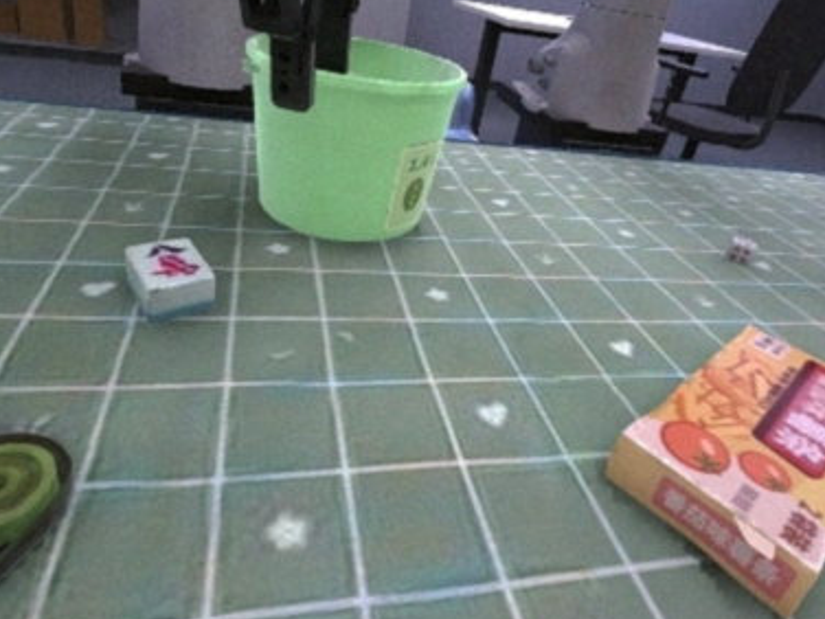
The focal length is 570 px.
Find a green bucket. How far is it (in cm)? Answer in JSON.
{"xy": [378, 132], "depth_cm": 34.1}
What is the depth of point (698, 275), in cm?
42.4
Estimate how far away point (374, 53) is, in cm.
45.0
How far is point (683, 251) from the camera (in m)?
0.460
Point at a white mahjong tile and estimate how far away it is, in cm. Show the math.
Pixel: (174, 288)
Edges: (131, 287), (210, 268)
Apparent span = √((210 − 131)² + (287 − 268)²) = 81 px
Actual span ≈ 4.2 cm
Depth = focal length × actual span ÷ apparent span = 570 × 4.2 ÷ 81 = 29.6 cm
